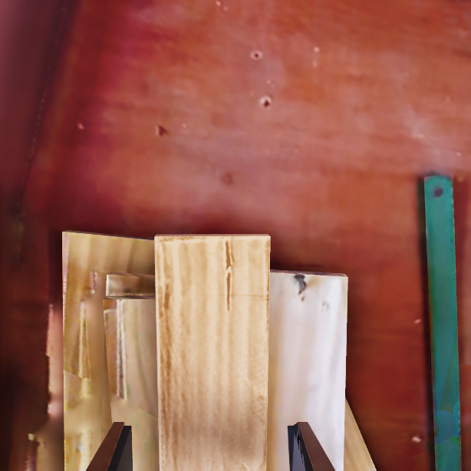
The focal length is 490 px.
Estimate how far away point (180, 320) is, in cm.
19.6
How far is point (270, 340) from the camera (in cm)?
21.2
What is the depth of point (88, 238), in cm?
21.2
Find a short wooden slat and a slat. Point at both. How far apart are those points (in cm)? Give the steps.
Short wooden slat: pixel (199, 302), depth ≈ 19.5 cm
Slat: pixel (135, 288), depth ≈ 20.9 cm
Offset in the image plane ≈ 2.8 cm
Depth offset = 20.9 - 19.5 = 1.4 cm
Distance = √(offset in the image plane² + depth offset²) = √(2.8² + 1.4²) = 3.1 cm
